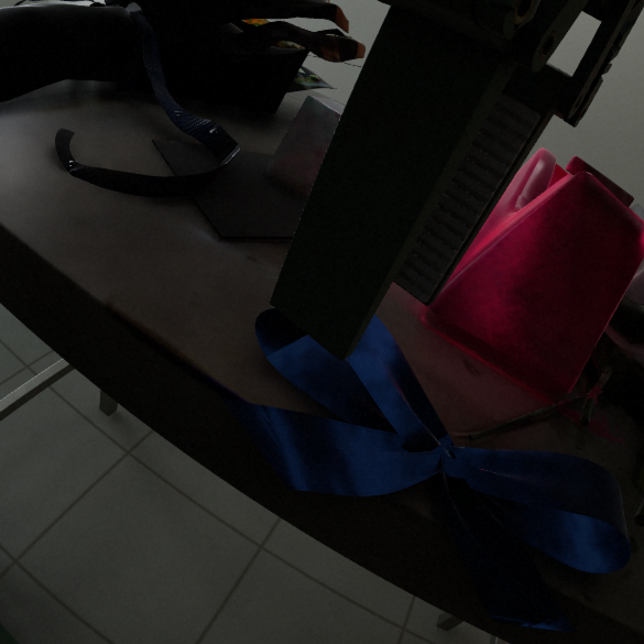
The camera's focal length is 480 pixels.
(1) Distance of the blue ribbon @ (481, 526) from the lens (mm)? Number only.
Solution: 116
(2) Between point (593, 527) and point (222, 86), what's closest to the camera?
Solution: point (593, 527)
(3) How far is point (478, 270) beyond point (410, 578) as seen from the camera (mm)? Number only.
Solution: 58
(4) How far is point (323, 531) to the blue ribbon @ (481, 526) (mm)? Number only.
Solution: 48
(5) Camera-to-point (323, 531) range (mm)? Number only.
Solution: 135
